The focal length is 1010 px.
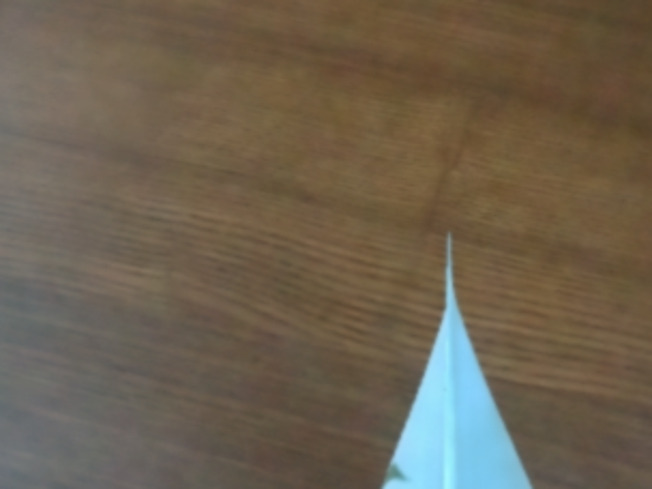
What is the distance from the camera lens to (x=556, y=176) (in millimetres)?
336

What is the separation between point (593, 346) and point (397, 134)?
102mm

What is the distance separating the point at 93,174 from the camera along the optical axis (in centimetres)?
36.0

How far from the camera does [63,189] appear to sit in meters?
0.36

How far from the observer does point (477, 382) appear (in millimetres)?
95

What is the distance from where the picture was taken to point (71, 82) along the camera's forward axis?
14.99 inches

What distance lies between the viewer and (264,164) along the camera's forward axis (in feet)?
1.16

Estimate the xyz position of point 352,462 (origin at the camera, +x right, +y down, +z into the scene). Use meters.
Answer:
(0.008, 0.065, 0.297)

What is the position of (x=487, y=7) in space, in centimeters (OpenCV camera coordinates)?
(6.0, -8.6, 37.5)

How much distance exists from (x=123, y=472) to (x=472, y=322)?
115mm

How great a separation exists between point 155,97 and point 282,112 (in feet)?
0.15

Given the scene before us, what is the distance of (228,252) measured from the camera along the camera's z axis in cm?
33.8

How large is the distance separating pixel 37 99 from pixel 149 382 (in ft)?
0.39

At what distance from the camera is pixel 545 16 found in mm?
370

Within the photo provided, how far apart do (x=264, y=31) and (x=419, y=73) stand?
60 mm

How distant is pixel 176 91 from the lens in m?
0.37

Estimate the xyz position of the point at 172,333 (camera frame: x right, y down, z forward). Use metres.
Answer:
(-0.048, 0.028, 0.326)
